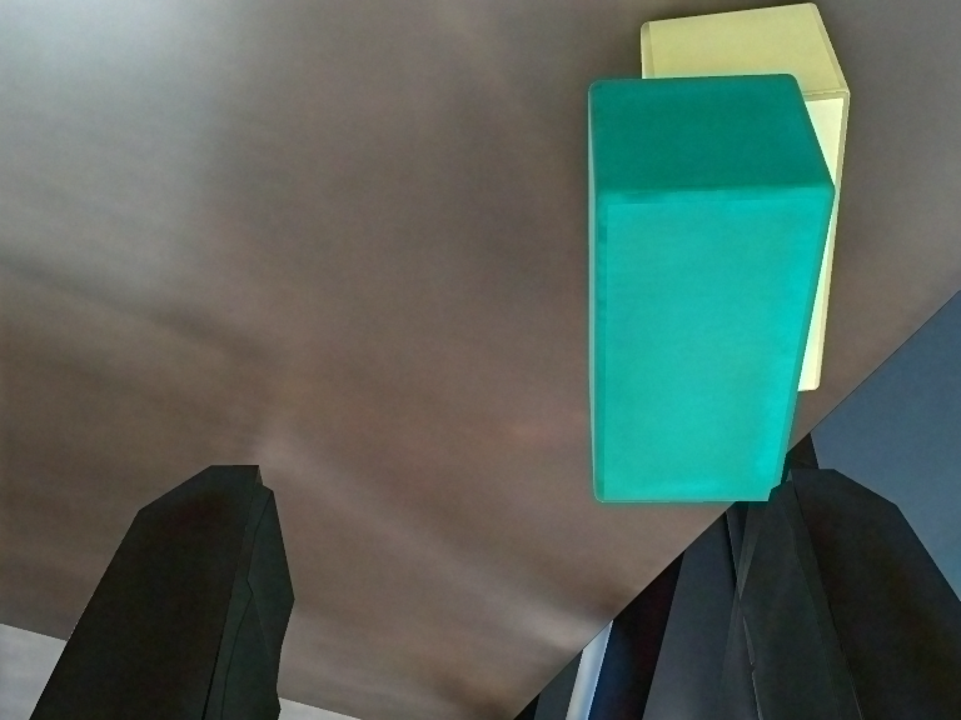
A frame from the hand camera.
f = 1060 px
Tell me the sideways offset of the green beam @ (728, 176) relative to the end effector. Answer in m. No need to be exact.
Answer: 0.03 meters to the right
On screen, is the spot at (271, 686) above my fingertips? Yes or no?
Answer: no
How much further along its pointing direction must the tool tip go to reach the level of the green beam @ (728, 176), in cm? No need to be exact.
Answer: 4 centimeters
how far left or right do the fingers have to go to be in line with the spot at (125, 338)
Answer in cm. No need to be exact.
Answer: 8 centimeters to the left
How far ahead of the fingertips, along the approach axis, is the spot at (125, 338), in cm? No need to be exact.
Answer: 10 centimeters
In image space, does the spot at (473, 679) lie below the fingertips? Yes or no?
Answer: yes
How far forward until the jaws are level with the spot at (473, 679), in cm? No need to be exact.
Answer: 10 centimeters
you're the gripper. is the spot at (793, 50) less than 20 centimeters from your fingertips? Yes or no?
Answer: yes
